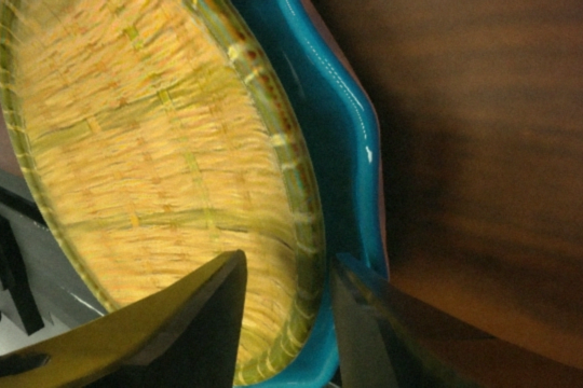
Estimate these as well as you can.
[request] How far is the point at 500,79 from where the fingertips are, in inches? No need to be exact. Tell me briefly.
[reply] The point at 500,79 lies roughly 3 inches from the fingertips.
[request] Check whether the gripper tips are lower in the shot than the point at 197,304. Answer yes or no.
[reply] No.
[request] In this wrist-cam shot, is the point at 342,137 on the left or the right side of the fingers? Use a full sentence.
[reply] The lateral correction needed for the point at 342,137 is to the right.
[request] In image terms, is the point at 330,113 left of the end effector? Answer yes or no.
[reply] no
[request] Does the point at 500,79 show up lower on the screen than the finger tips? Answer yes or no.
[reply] No.
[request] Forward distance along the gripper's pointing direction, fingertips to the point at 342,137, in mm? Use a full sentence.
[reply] To be level with the point at 342,137, the gripper must still advance 25 millimetres.
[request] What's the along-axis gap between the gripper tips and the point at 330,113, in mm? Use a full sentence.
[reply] Ignoring sideways offset, the point at 330,113 is ahead of the fingertips along the gripper's pointing direction by 30 millimetres.
